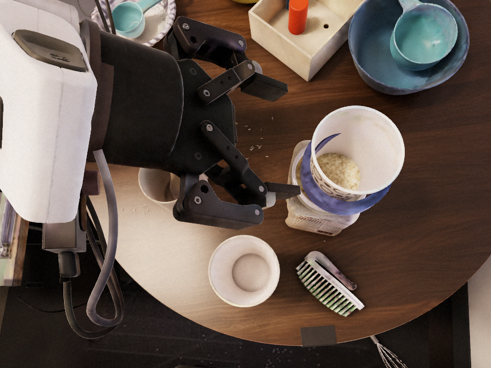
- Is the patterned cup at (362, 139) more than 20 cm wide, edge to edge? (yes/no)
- No.
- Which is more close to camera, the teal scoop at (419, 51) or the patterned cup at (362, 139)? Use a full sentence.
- In the depth comparison of the teal scoop at (419, 51) and the patterned cup at (362, 139), the closer one is the patterned cup.
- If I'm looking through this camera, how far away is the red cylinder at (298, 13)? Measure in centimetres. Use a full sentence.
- Seen from the camera, the red cylinder at (298, 13) lies at a depth of 53.3 cm.
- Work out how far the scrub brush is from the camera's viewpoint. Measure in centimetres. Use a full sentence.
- The z-distance from the camera to the scrub brush is 49.8 cm.
